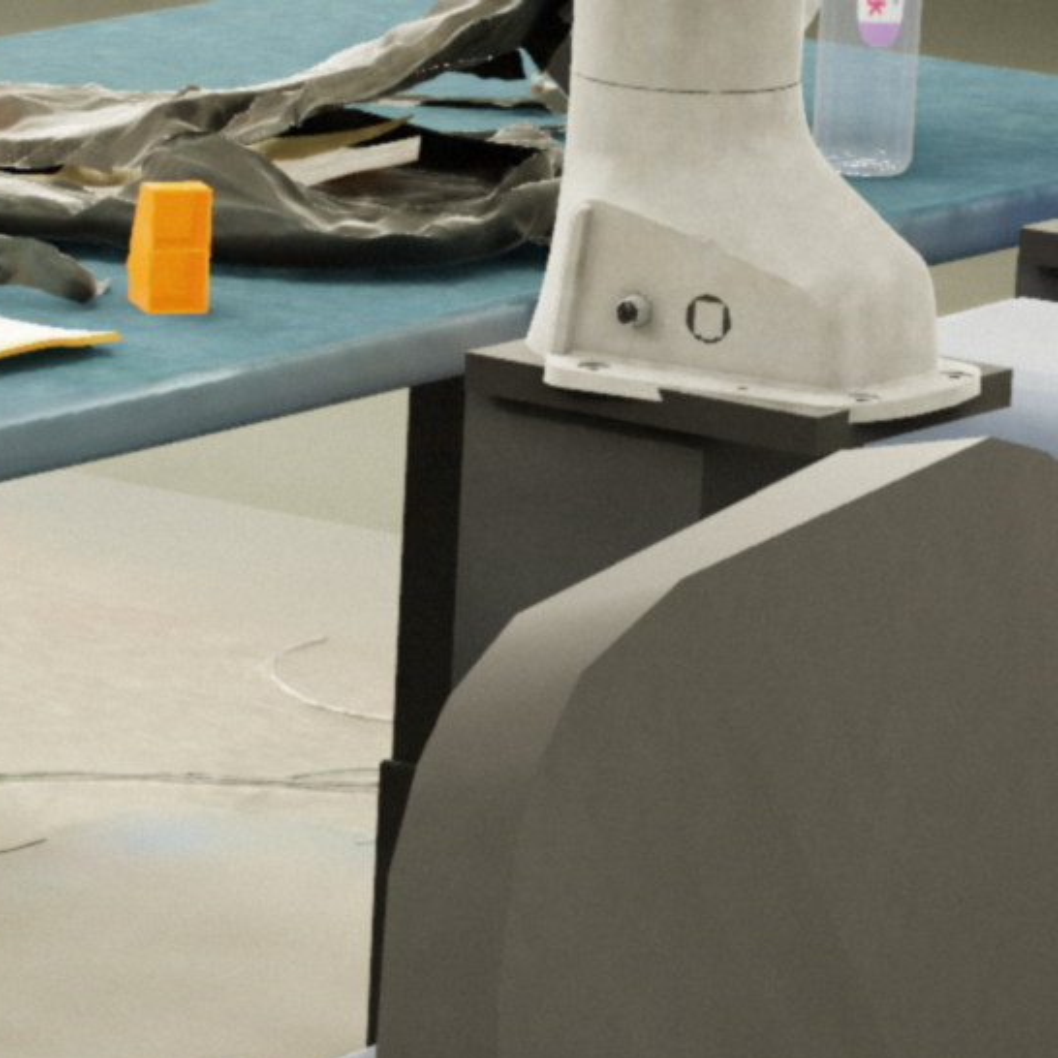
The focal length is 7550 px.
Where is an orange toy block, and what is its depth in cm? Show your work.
Location: (179, 245)
Opposite edges: (169, 182), (169, 313)
Size in the image = 313 - 182 = 131 px
True size ≈ 6.6 cm
Depth = focal length · true size / size in the image = 7550 · 6.6 / 131 = 380.4 cm
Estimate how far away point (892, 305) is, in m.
3.57
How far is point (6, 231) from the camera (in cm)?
395.2
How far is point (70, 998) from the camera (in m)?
5.40
